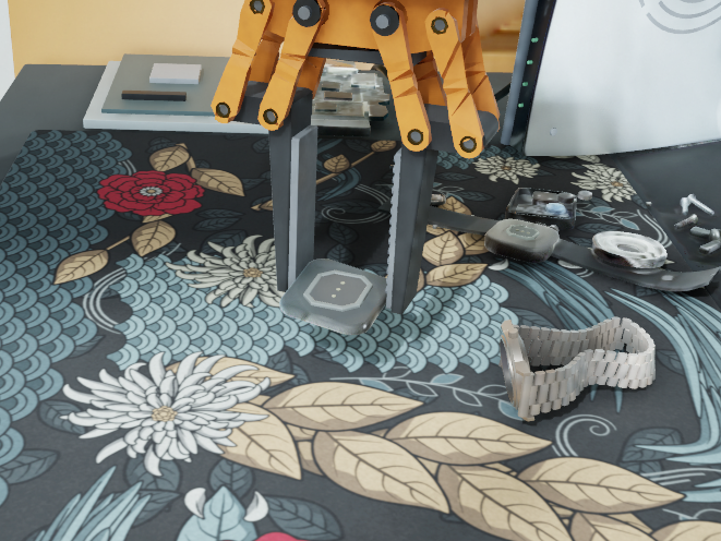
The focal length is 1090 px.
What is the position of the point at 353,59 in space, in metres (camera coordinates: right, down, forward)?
(-0.002, -0.075, 0.384)

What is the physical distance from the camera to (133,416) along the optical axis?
39.8 cm

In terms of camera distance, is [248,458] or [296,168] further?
[296,168]

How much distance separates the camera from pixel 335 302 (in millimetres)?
411

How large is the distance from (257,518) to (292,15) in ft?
0.57

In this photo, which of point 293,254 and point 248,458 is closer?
point 248,458

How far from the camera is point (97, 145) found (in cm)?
62.9

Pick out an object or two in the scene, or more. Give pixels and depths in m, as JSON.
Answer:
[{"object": "dark grey square watch", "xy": [361, 293], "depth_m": 0.416}, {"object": "wristwatch", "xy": [521, 397], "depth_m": 0.396}]

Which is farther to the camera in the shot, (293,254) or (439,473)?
(293,254)

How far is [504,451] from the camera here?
1.289 feet

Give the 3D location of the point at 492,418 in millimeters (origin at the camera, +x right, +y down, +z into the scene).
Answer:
(50, 56, 411)

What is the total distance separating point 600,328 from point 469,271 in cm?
8.9

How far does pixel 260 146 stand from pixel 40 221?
153mm

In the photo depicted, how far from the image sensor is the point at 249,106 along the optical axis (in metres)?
0.40

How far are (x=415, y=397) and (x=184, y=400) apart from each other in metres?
0.09

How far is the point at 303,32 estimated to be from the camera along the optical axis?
0.38m

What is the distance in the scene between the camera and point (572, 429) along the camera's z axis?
16.04 inches

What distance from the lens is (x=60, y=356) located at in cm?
43.1
